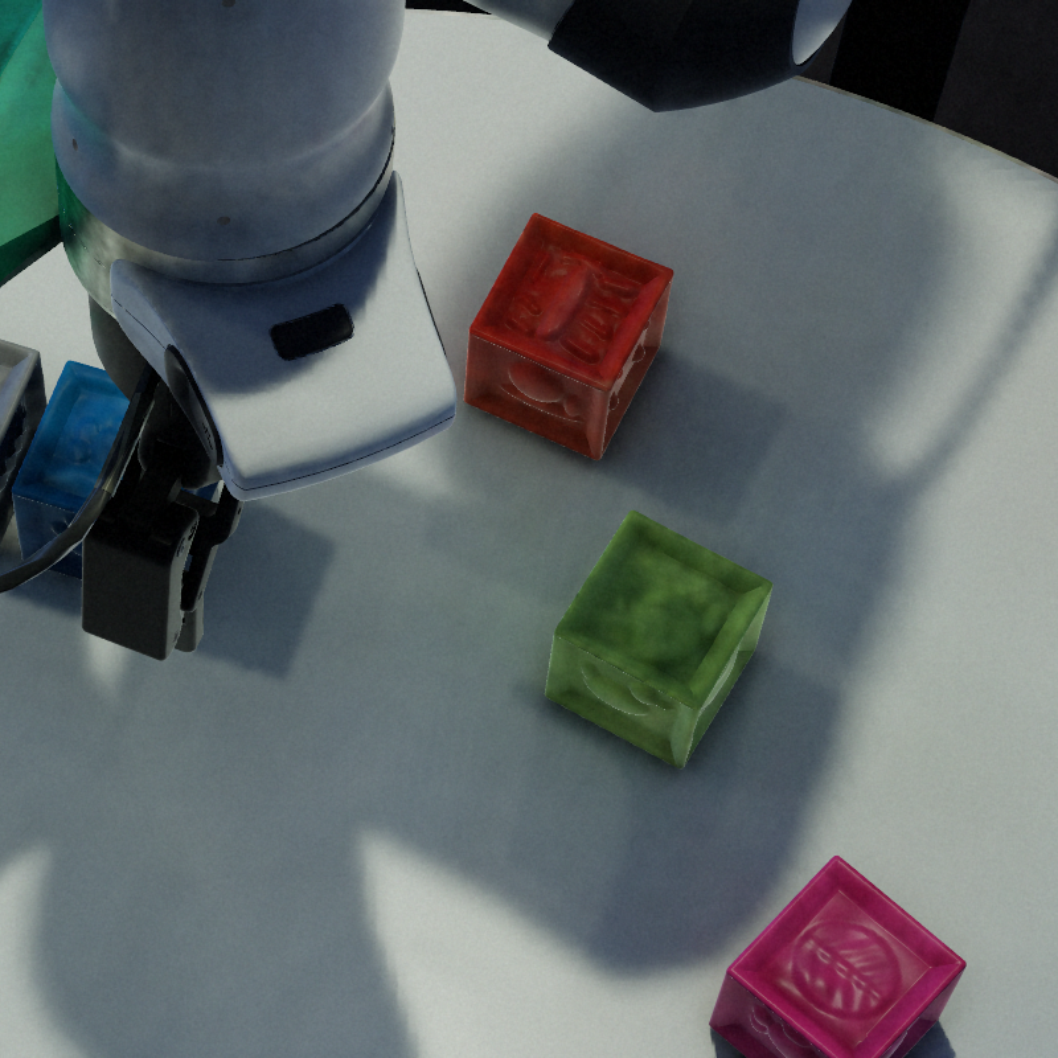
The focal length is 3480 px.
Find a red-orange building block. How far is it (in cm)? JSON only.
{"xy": [538, 332], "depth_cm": 118.4}
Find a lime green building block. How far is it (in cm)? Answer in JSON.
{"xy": [643, 601], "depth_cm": 113.8}
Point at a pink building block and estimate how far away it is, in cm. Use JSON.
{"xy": [870, 996], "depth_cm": 107.9}
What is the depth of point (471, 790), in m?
1.163
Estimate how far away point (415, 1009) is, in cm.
112.8
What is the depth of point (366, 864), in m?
1.151
